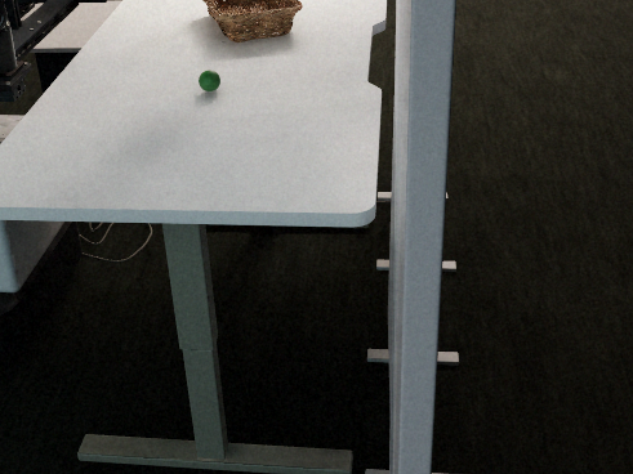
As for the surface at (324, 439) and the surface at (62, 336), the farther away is the surface at (62, 336).
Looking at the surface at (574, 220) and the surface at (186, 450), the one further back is the surface at (574, 220).
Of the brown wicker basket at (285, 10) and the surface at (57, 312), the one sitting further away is the surface at (57, 312).
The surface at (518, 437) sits 205cm from the camera.
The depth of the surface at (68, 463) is 200cm.
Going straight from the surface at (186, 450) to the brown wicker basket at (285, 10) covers 100cm.
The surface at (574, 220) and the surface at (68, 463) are 165cm apart.
